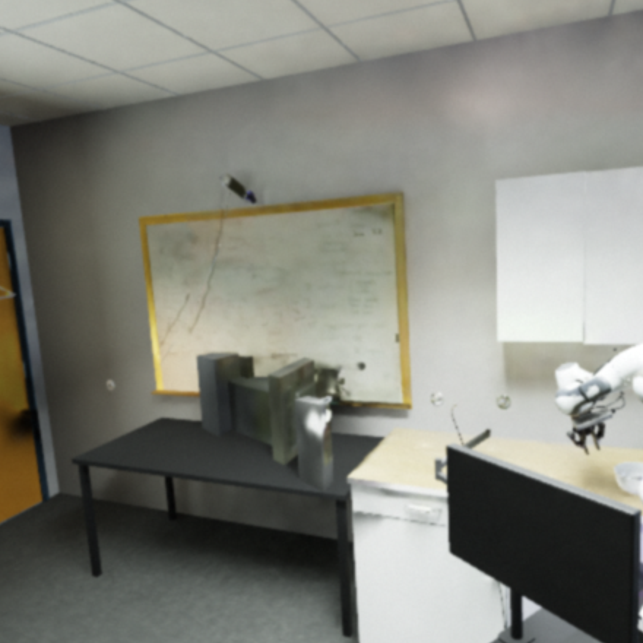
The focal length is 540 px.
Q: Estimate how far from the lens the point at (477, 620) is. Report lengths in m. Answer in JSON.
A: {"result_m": 2.1}
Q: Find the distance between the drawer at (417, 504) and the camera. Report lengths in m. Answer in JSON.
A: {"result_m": 2.1}
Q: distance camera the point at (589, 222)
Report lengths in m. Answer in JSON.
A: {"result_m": 2.3}
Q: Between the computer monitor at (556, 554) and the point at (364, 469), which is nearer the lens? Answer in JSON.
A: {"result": "computer monitor at (556, 554)"}
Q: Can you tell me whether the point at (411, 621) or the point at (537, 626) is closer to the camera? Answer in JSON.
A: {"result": "point at (537, 626)"}
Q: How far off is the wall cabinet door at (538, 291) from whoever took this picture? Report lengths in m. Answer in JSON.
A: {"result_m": 2.4}
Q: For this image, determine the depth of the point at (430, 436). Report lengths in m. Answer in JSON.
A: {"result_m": 2.6}
